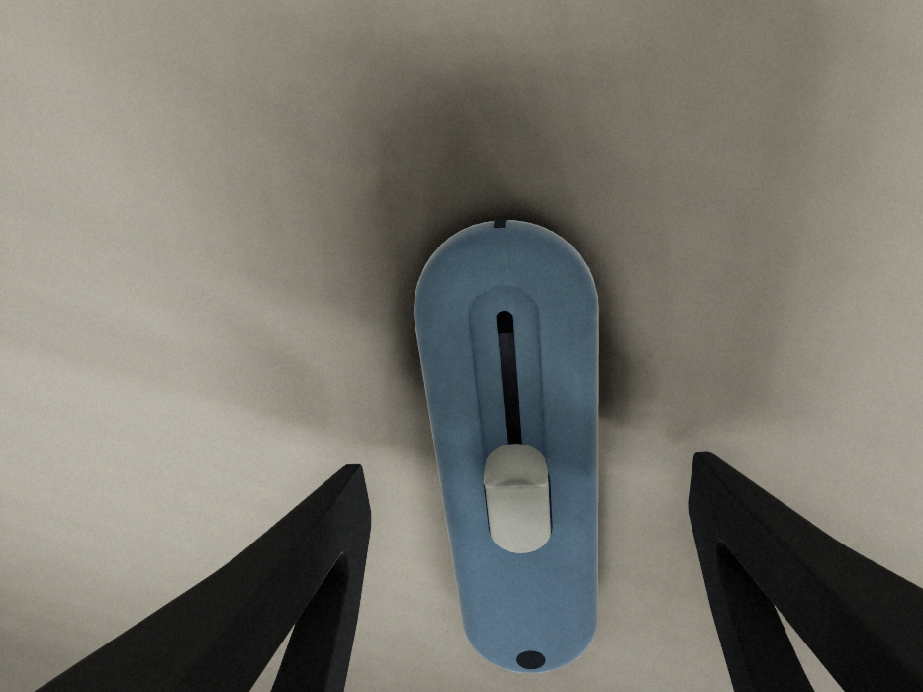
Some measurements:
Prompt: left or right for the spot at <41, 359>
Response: left

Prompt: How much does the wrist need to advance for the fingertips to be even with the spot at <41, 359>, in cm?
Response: 1.5

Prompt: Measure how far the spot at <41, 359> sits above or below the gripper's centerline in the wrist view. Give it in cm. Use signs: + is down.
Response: -1.7

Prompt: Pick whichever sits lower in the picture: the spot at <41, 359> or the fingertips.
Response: the fingertips

